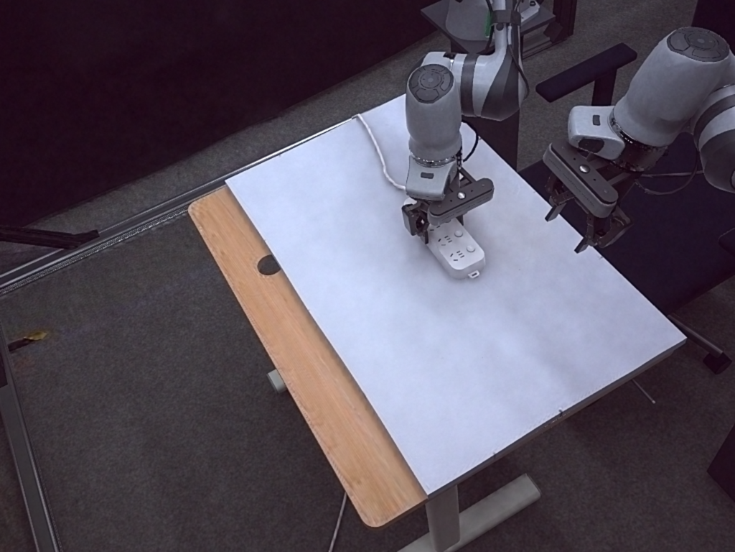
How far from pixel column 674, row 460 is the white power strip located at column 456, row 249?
0.87 m
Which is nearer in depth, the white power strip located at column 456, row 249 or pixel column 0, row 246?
The white power strip located at column 456, row 249
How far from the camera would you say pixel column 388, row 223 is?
1.46 m
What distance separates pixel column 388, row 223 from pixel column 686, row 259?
0.65 m
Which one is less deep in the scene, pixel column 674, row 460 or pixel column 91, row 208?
Pixel column 674, row 460
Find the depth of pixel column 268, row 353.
1.34 m
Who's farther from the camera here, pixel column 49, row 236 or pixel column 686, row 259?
Pixel column 49, row 236
